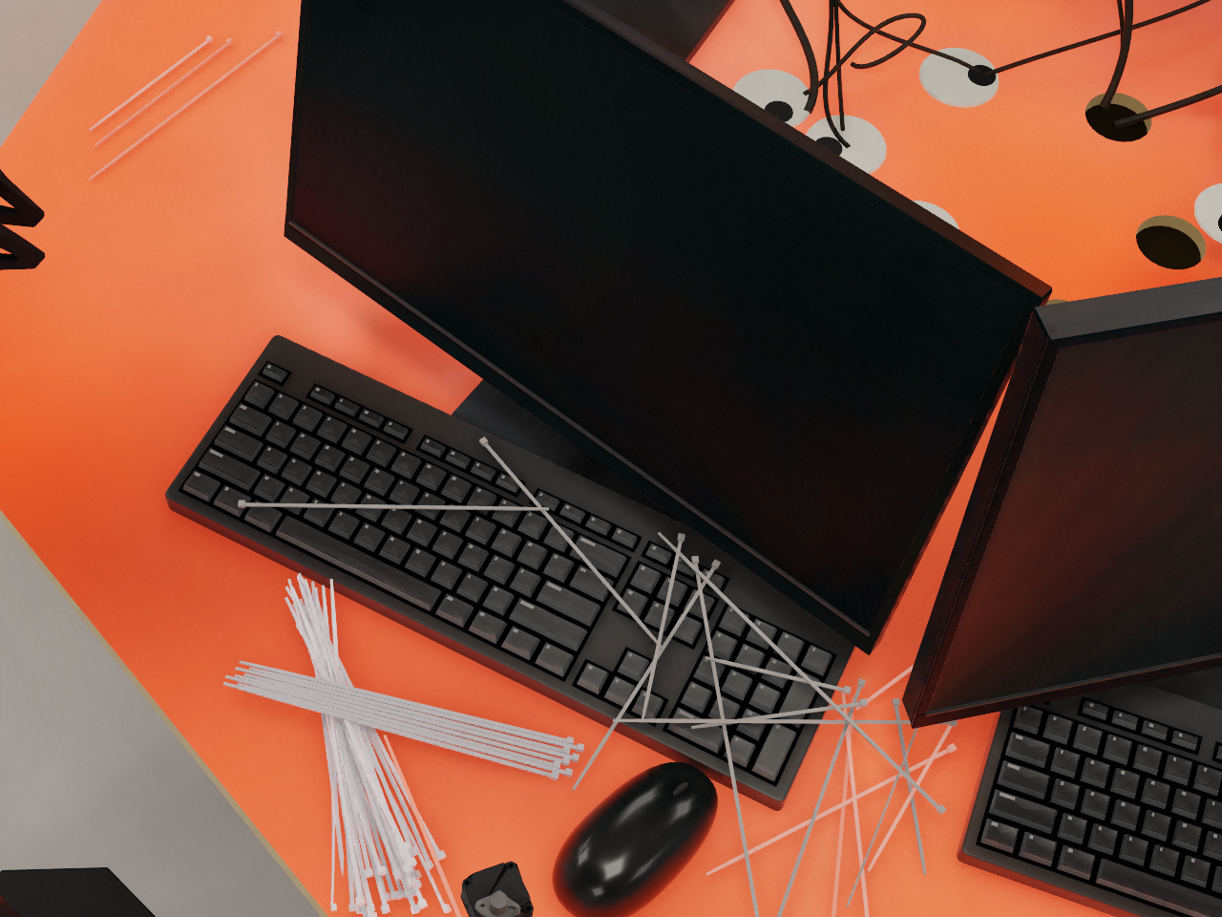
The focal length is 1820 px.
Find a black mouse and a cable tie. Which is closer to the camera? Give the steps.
Black mouse: pixel (621, 848), depth ≈ 101.8 cm
Cable tie: pixel (378, 506), depth ≈ 114.0 cm
Depths: 101.8 < 114.0
Closer to the camera: black mouse
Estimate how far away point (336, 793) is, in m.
1.064
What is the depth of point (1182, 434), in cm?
82.4
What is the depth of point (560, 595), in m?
1.116
